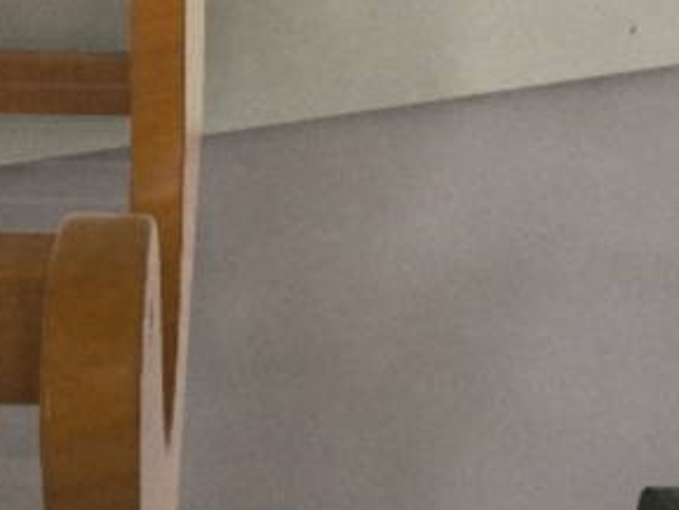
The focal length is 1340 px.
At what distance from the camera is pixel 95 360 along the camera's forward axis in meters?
0.15

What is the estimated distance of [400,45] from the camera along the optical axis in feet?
1.51

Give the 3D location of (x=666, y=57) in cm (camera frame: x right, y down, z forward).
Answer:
(11.3, -6.9, 46.8)

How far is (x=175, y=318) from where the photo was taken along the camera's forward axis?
268 mm

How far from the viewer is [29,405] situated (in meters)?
0.16

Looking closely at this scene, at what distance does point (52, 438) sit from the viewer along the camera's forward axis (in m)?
0.15

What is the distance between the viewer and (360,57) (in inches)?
18.12

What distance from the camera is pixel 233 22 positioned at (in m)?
0.45

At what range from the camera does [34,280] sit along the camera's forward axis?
0.15 meters

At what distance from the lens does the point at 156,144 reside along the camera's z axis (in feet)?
0.90

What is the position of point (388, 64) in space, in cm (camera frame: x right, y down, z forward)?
(1.7, -6.6, 46.2)
